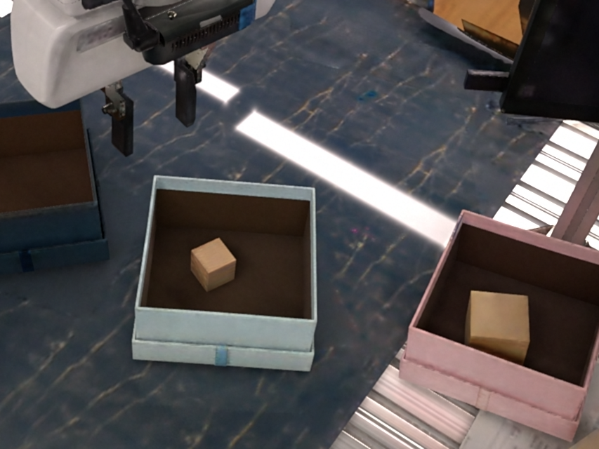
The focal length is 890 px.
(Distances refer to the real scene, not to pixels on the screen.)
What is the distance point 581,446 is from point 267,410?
0.25 m

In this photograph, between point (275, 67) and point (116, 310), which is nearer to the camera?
point (116, 310)

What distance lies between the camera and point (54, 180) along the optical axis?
2.831 ft

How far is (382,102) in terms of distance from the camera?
101.0 centimetres

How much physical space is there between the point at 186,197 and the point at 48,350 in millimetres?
182

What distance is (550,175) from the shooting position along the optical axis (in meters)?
0.97

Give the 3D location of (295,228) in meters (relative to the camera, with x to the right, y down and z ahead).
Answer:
(-0.004, 0.004, 0.847)

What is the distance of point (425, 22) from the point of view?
3.674 ft

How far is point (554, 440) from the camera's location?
74.5 cm

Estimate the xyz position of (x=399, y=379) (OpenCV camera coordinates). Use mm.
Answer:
(87, 135, 777)

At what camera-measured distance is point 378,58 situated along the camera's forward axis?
1.06 meters

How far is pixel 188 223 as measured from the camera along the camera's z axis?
84.3 centimetres

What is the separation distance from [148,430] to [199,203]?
215mm

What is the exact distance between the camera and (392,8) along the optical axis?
1132mm

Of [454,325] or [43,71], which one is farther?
[454,325]

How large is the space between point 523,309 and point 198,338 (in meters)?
0.28

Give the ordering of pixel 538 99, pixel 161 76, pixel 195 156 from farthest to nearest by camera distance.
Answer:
pixel 161 76 > pixel 195 156 > pixel 538 99

